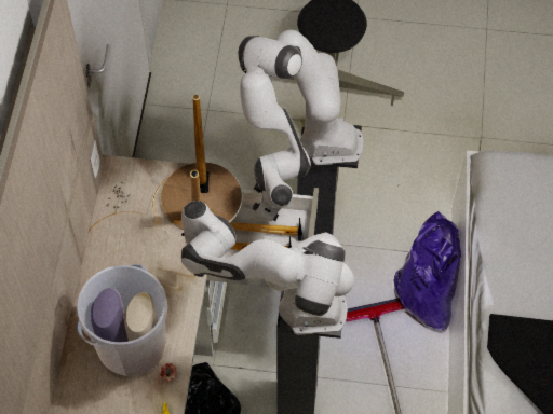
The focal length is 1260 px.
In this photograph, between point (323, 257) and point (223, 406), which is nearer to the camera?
point (323, 257)

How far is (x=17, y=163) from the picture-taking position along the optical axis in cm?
332.6

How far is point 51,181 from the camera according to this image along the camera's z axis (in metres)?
3.71

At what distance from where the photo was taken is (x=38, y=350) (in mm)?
3755

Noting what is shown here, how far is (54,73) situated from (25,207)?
0.43 meters

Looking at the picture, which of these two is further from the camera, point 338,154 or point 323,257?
point 338,154

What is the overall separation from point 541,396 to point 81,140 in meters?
1.73

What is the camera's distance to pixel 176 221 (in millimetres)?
4315

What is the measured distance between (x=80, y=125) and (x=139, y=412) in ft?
3.06

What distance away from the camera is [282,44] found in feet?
12.72

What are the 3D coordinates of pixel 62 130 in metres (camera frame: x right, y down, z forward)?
(-0.644, -0.229, 3.787)

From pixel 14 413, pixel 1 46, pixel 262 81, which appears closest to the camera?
pixel 1 46

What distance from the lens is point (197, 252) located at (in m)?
3.69

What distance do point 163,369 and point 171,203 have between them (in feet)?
2.04

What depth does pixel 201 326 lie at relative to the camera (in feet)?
15.38

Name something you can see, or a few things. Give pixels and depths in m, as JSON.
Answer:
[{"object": "floor squeegee", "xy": [373, 308], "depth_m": 4.991}, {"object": "yellow brown wooden leg", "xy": [201, 163], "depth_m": 4.301}, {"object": "purple plastic bag", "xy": [433, 277], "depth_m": 4.867}]

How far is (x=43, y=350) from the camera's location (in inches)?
150.55

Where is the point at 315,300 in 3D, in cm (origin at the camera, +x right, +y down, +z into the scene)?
(10.9, 25.9, 349.1)
